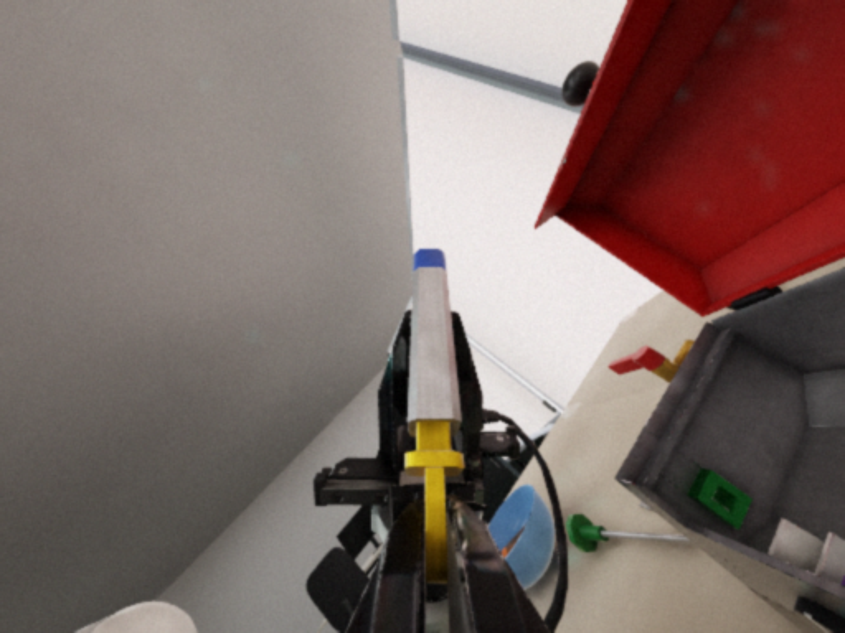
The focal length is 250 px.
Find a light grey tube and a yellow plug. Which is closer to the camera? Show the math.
Light grey tube: pixel (426, 337), depth ≈ 9.4 cm
Yellow plug: pixel (434, 442), depth ≈ 7.3 cm
Depths: 7.3 < 9.4
Closer to the camera: yellow plug
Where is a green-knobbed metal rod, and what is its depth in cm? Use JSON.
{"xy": [583, 539], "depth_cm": 27.1}
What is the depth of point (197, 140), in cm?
127.0
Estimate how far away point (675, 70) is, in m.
0.142
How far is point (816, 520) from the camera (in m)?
0.120
